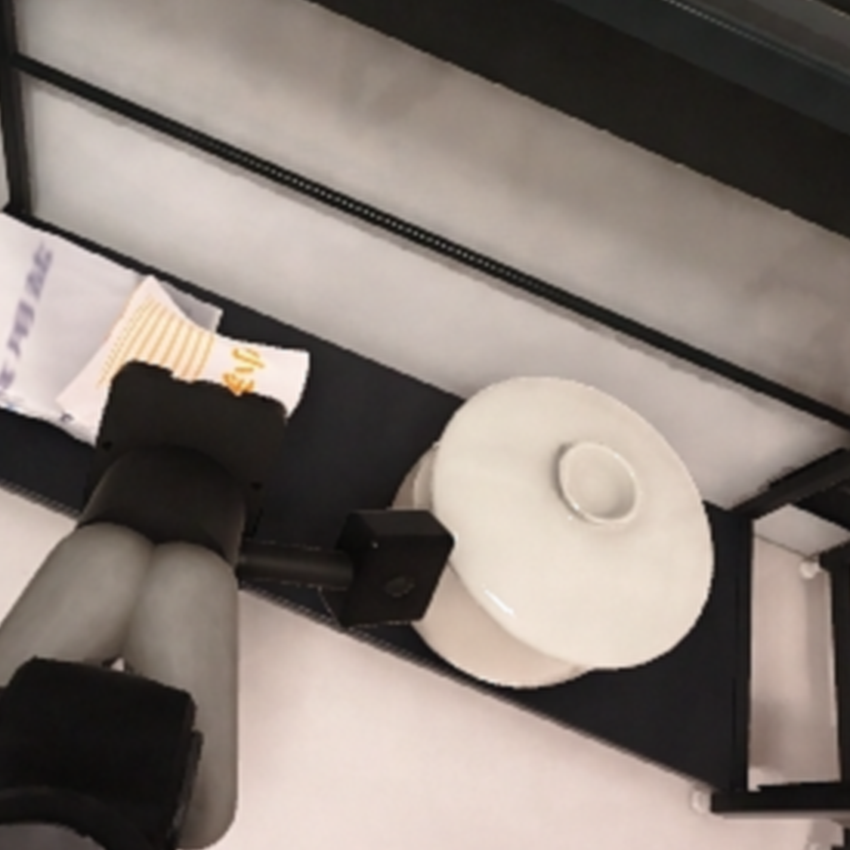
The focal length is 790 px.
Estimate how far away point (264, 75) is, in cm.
36.5
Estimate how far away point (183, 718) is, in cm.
21.1
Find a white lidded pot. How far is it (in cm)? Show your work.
Pixel: (635, 579)
Edges: (460, 411), (685, 636)
Size in pixels = √((685 − 460)² + (636 − 411)²) = 318 px
True size ≈ 13.6 cm
Distance = focal length × true size ÷ size in pixels = 790 × 13.6 ÷ 318 = 33.8 cm
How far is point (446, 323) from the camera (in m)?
0.460
